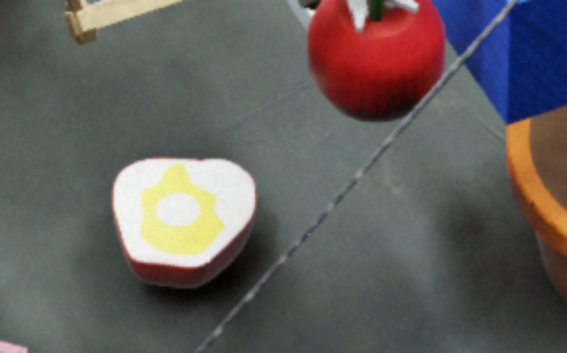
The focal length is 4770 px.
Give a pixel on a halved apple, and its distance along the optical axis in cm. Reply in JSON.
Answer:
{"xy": [206, 206], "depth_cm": 173.8}

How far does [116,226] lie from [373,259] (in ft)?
0.316

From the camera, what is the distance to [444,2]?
1641mm

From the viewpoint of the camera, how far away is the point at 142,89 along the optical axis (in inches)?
71.36

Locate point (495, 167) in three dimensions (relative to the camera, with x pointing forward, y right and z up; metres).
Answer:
(1.784, 0.079, 0.003)

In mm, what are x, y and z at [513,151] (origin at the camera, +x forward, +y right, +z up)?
(1710, 82, 9)

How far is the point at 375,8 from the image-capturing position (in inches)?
62.48

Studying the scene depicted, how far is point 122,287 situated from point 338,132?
0.110 metres

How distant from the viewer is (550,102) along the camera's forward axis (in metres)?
1.622

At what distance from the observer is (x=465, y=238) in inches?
69.32

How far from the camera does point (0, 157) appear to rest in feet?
5.872

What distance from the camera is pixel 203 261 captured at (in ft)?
5.645

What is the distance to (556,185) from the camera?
1.699 metres
